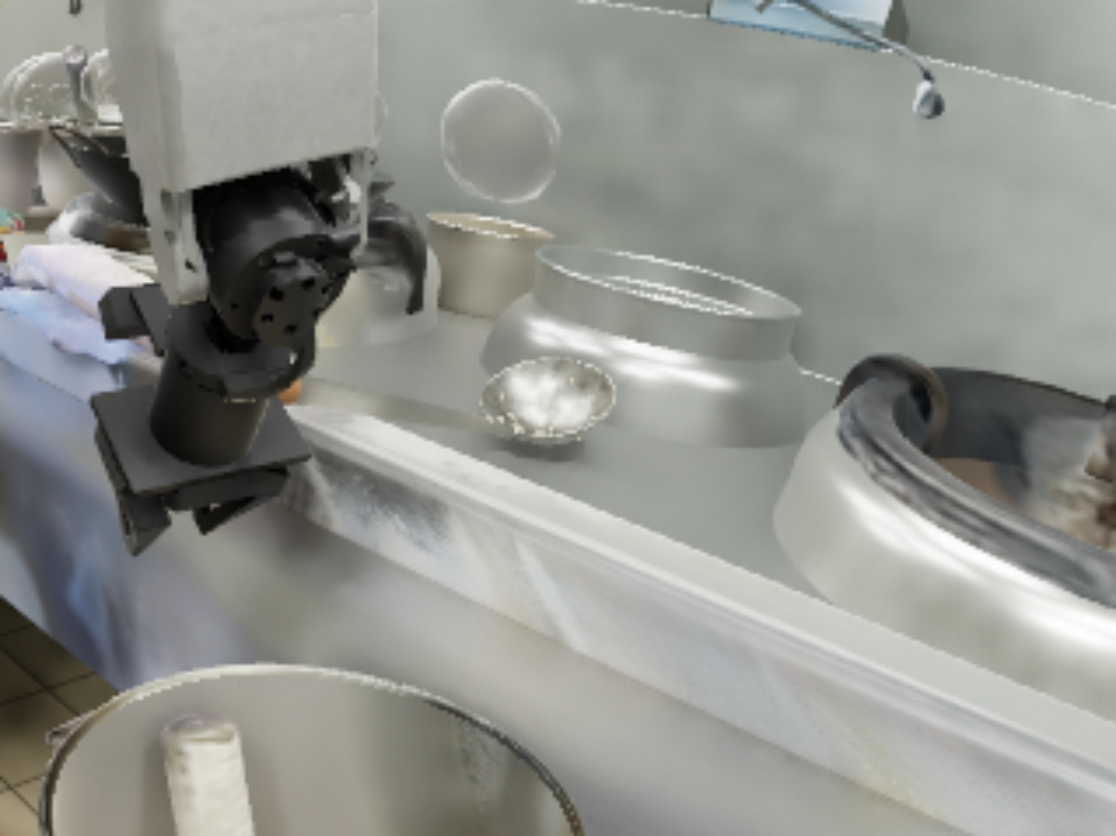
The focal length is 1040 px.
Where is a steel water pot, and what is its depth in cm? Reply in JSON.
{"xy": [708, 365], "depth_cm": 107.9}
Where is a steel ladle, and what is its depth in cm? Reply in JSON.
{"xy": [540, 414], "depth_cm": 101.2}
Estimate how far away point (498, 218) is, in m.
1.637
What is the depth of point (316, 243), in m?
0.424
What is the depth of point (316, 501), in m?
0.705
